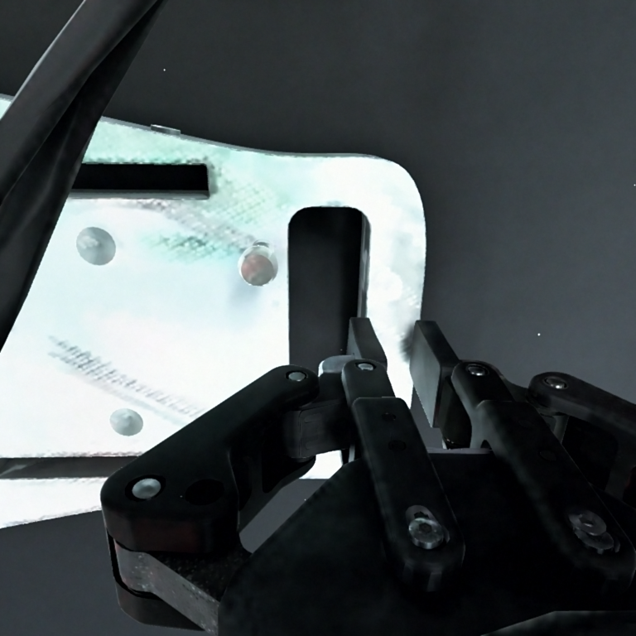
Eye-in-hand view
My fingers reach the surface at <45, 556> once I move 16.4 cm to the left, 12.7 cm down and 2.1 cm forward.
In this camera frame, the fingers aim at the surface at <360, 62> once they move up.
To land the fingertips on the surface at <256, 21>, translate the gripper 4.6 cm to the left, 10.5 cm up and 2.2 cm forward.
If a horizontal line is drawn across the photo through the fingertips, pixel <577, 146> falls above it.
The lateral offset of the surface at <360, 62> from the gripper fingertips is 1.2 cm to the left.
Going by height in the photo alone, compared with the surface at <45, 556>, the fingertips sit higher.
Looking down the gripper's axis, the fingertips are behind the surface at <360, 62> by 2.3 cm.
